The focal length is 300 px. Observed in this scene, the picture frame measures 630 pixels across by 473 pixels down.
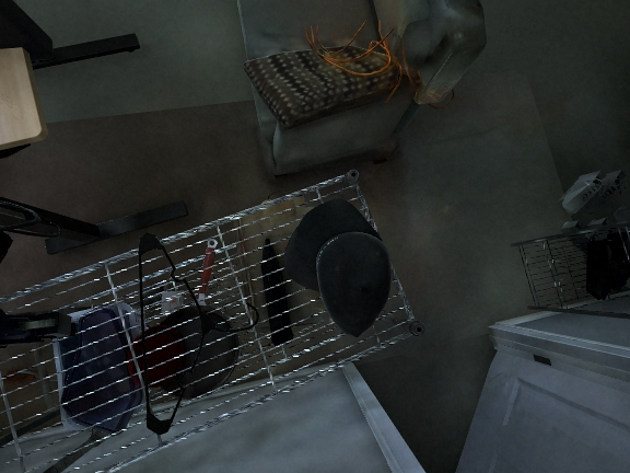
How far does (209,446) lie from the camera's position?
3.228ft

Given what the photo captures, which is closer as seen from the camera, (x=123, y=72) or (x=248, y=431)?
(x=248, y=431)

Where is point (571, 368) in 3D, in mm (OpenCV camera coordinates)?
(1039, 531, 1146)

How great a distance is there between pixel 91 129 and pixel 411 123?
183.8 centimetres

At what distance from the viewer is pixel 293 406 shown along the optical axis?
1146 mm

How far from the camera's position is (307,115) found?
113.0cm

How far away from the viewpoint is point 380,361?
5.276 ft

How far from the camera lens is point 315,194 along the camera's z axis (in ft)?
5.711

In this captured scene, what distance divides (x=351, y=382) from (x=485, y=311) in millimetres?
972

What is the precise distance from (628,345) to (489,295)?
2.265 ft

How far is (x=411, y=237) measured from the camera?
172.6 centimetres

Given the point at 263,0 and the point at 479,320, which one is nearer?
the point at 263,0

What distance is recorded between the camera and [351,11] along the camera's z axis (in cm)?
139.8

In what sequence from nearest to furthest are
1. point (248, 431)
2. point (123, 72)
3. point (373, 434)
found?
point (373, 434)
point (248, 431)
point (123, 72)

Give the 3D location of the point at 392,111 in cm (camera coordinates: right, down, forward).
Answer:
(34.5, -55.0, 130.0)

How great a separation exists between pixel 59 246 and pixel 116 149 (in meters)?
0.578

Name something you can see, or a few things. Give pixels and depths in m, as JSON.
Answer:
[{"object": "black baseball cap", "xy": [356, 264], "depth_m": 0.533}, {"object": "black clothes hanger", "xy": [149, 244], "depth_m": 0.665}, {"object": "wire rack", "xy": [78, 454], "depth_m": 0.804}]

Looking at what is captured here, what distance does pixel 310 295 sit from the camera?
0.943 metres
